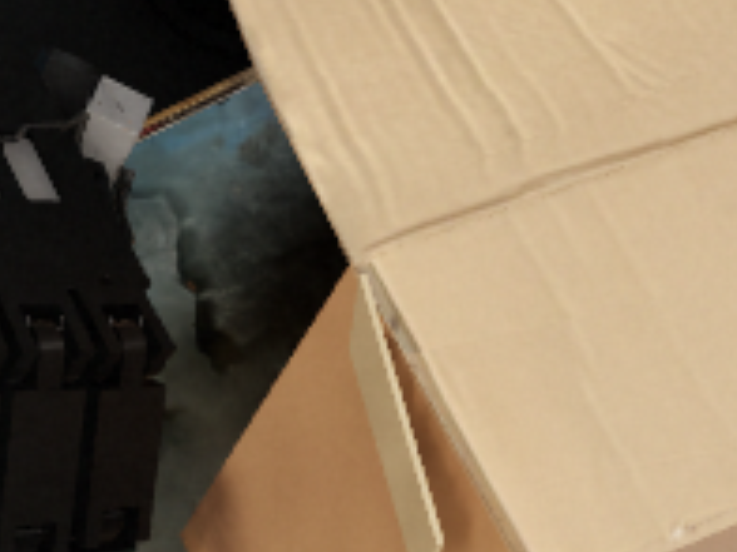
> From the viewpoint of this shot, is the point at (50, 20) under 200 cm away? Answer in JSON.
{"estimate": true}
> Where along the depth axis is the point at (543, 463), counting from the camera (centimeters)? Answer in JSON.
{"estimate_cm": 41.7}
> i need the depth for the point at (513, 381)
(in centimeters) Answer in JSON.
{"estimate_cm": 42.7}
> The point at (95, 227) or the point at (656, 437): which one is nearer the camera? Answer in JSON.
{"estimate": "point at (656, 437)"}
